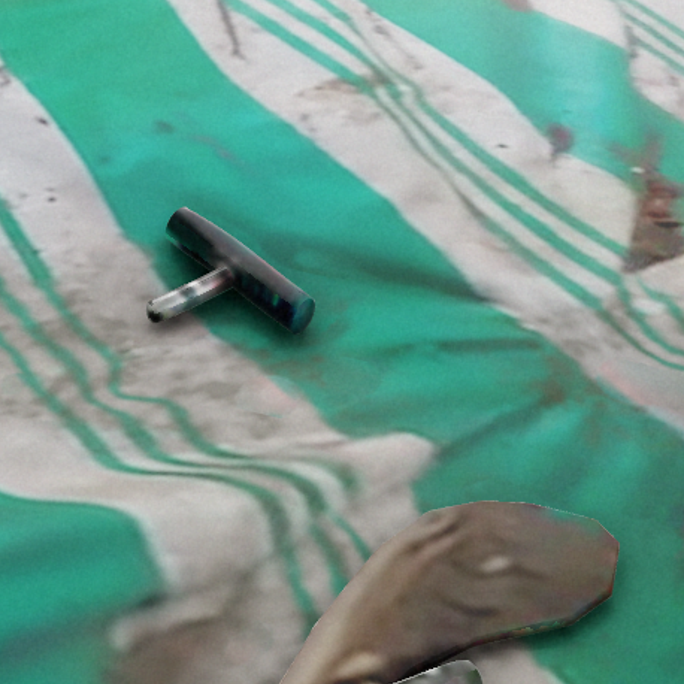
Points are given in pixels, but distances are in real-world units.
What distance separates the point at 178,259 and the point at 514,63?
20.0cm

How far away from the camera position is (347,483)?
388 millimetres

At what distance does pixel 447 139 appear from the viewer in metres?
0.535

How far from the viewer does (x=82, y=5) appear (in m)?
0.595

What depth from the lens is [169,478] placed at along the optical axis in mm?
382

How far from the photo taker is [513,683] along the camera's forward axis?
33.4cm

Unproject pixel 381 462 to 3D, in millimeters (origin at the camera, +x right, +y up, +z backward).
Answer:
(12, -35, -396)

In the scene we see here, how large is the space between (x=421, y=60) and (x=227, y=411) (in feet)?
0.753

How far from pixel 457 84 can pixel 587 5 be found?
12.4 centimetres

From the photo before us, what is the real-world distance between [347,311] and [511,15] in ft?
0.782

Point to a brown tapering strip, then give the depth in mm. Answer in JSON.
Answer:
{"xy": [414, 629], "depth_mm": 340}

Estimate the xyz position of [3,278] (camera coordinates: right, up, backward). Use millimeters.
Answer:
(-114, 22, -469)

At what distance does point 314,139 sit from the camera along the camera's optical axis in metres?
0.528

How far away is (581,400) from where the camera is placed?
0.426 metres

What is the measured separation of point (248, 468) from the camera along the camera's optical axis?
38.9cm
